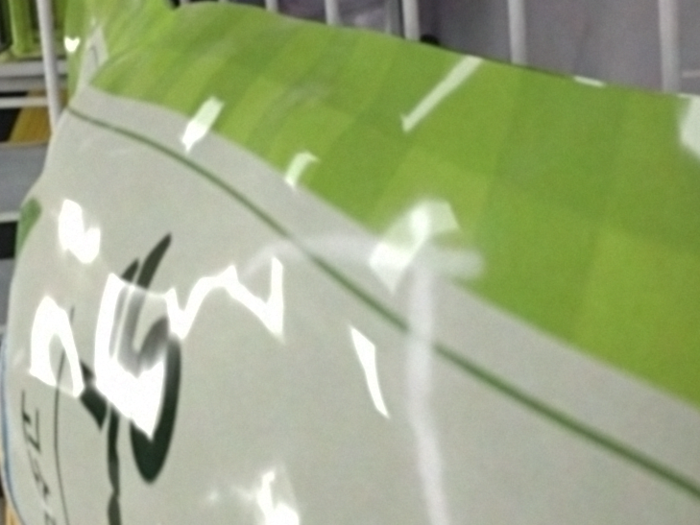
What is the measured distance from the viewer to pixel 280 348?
0.214ft

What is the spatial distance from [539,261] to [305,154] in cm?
2.2

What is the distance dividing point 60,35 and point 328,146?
1532 millimetres

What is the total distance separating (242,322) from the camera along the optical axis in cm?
7.0

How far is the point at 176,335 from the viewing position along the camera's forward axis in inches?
3.13

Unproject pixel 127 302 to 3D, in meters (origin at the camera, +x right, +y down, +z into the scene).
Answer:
(-0.020, 0.004, 0.089)

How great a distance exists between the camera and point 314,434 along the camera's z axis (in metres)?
0.063

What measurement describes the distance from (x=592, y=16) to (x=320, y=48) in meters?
1.336

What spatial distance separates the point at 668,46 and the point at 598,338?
57mm

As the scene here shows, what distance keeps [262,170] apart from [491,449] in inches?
1.21

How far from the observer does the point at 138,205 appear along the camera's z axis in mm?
95

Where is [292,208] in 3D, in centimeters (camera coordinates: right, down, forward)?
(-0.4, -0.4, 6.7)

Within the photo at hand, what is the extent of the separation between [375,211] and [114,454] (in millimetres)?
41

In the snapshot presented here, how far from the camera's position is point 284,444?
65 millimetres

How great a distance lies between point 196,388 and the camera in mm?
75

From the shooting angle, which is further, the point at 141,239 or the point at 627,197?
the point at 141,239

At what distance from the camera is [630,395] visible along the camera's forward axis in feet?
0.157

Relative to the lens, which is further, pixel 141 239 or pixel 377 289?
pixel 141 239

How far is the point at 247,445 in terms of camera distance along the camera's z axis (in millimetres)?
69

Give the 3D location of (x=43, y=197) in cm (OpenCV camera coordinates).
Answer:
(-3.7, -0.8, 12.0)
